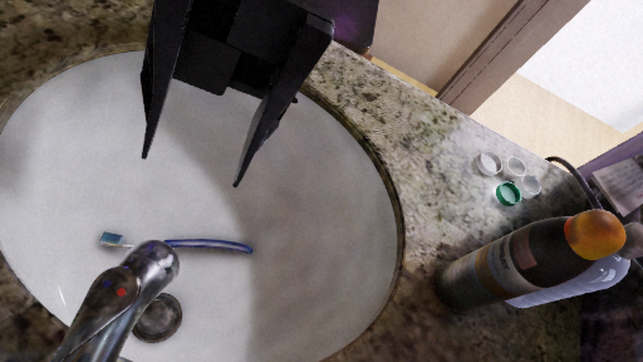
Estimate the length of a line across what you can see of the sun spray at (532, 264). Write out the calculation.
Physical size ≈ 5.2 cm
Endpoints: (520, 227), (541, 290)
Size in pixels = √((541 − 520)² + (290 − 227)²) = 66 px
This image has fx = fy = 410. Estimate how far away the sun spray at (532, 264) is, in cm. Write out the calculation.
Depth = focal length × physical size / size in pixels = 410 × 5.2 / 66 = 32.3 cm
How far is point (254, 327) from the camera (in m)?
0.500
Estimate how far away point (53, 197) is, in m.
0.477
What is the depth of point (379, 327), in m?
0.402
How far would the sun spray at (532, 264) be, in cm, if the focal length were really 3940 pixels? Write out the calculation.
Depth = focal length × physical size / size in pixels = 3940 × 5.2 / 66 = 310.4 cm
